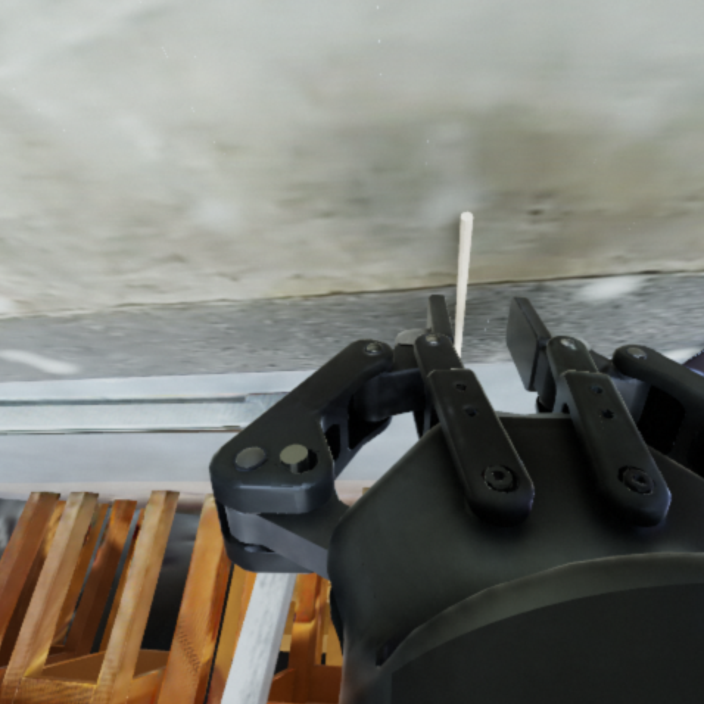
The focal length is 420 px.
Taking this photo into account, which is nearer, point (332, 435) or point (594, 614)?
point (594, 614)

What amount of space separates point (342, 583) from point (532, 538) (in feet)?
0.10

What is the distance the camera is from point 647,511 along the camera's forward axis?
2.62 inches

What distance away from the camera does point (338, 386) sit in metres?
0.11

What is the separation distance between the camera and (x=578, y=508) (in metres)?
0.07

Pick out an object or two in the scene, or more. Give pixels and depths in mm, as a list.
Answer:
- thin wooden skewer [464,231]: 135 mm

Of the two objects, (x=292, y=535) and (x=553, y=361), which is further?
(x=553, y=361)

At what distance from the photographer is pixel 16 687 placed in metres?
1.10

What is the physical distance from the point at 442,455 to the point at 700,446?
7.5 centimetres

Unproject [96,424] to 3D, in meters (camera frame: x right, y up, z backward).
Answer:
(-0.185, -0.052, -0.363)

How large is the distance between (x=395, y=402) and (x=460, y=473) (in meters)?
0.05

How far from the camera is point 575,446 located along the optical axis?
0.285 ft

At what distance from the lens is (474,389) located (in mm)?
96

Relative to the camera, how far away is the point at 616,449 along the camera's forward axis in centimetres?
7.7

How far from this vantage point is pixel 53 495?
1290 mm

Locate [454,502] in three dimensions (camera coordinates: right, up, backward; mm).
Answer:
(20, -27, -78)

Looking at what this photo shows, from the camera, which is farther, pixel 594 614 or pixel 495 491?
pixel 495 491

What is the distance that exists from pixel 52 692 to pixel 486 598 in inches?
53.61
